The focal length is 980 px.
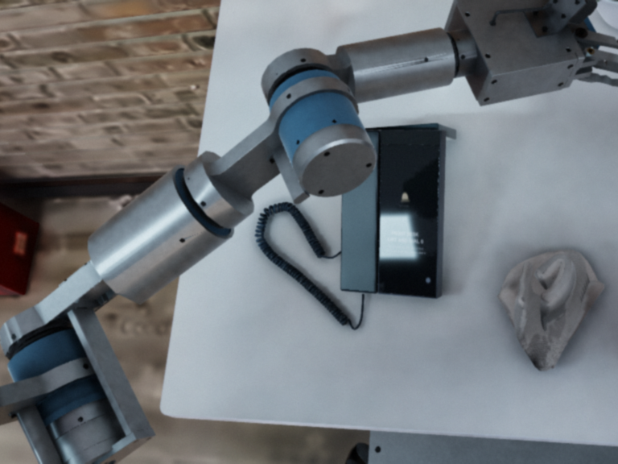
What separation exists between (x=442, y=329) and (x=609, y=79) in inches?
15.92

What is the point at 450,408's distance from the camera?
3.567 ft

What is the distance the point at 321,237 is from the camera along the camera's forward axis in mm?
1216

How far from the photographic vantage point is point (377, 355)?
1139 millimetres

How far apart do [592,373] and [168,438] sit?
120.8 cm

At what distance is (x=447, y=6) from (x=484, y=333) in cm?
43.2

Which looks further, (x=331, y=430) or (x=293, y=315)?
(x=331, y=430)

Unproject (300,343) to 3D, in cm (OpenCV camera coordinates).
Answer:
(-1.0, 13.5, 118.0)

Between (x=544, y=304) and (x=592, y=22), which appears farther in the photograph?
(x=592, y=22)

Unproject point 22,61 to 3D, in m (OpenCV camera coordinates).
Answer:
(-0.503, -0.299, 1.712)

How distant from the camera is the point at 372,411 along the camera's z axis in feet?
3.672

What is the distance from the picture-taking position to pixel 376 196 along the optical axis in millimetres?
1126

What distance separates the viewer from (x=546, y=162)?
1139 mm

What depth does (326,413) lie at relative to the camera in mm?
1139

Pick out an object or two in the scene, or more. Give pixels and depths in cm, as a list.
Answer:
- grey cloth [550, 291]: 101.3 cm
- black coiled phone cord [281, 262]: 121.2 cm
- black telephone [418, 250]: 111.1 cm

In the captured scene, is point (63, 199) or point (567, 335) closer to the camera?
point (567, 335)

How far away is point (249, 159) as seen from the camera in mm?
737

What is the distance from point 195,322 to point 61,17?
599mm
